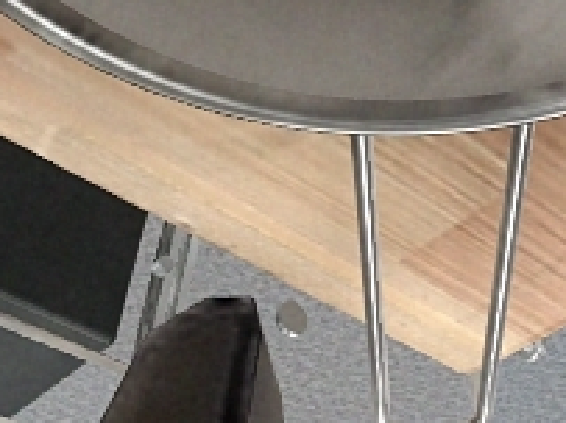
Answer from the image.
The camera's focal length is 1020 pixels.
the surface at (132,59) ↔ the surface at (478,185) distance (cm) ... 7.0
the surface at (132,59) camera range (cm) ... 10.2
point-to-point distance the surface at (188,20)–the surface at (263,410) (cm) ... 4.1
